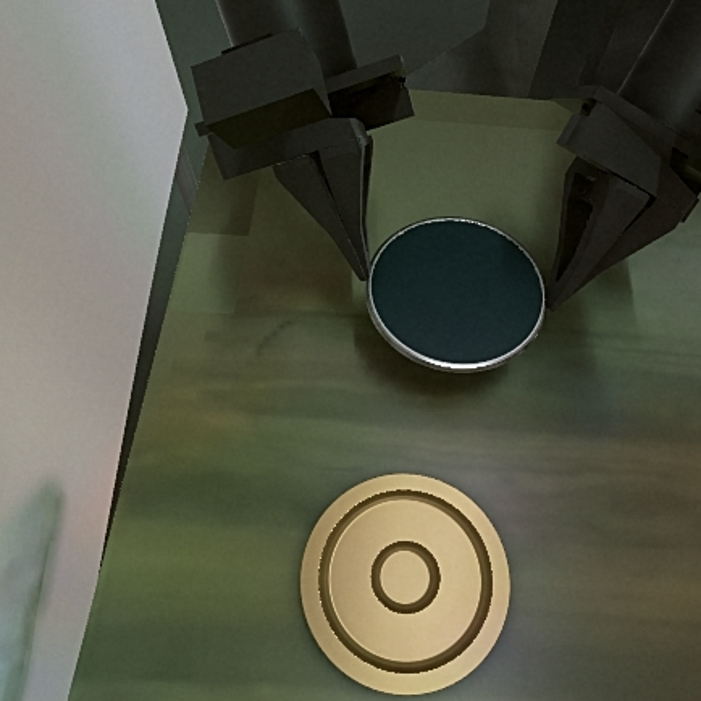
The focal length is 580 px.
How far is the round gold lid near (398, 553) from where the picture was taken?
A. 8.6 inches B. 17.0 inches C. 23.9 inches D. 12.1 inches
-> D.
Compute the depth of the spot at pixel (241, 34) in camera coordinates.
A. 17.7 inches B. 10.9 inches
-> B.
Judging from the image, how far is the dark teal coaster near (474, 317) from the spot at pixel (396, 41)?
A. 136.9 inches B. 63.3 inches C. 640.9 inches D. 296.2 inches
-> B.
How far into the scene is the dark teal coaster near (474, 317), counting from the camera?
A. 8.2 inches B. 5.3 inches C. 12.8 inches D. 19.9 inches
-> C.
